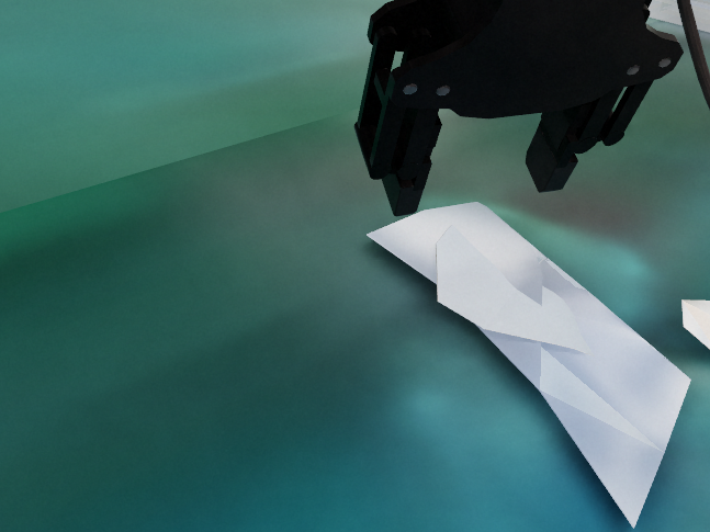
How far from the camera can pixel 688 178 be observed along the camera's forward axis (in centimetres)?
43.9

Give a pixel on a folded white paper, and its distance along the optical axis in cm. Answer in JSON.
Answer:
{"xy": [619, 438], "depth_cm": 26.4}

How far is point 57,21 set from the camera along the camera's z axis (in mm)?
636

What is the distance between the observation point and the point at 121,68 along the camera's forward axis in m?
0.554

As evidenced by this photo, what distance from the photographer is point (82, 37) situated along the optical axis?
60.5 cm

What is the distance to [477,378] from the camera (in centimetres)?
29.9

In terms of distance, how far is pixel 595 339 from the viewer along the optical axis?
0.307 meters

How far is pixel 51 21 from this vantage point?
636 millimetres

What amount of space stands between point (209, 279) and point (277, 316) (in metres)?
0.037

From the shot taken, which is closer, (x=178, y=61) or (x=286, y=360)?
(x=286, y=360)

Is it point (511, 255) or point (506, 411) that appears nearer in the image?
point (506, 411)

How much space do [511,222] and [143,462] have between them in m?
0.200

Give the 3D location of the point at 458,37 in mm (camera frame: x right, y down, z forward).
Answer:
(27, -61, 231)

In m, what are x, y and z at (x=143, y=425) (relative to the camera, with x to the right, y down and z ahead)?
(-0.064, 0.048, 0.277)

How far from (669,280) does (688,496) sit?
0.397ft

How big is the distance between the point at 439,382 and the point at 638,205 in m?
0.169

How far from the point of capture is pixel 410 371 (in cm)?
30.1

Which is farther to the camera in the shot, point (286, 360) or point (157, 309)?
point (157, 309)
